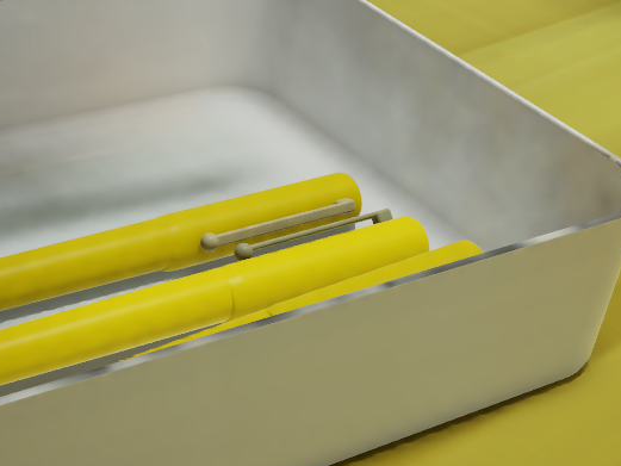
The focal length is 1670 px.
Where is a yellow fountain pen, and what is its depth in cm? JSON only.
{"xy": [64, 278], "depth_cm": 40.5}
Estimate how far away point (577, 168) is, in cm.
42.1
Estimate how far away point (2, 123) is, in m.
0.479
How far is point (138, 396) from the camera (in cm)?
31.7
